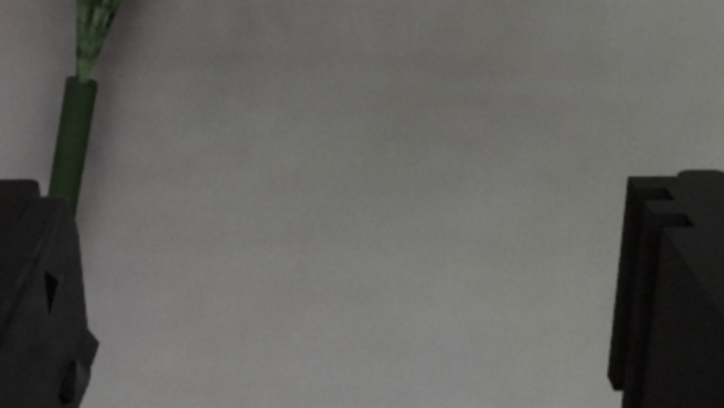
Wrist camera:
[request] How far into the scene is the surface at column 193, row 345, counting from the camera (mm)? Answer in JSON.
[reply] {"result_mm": 162}
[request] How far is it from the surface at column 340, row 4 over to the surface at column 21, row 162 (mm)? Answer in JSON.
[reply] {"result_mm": 56}
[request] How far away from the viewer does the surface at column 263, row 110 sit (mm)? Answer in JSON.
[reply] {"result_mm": 148}
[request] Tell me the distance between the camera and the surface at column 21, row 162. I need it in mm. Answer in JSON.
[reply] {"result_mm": 156}
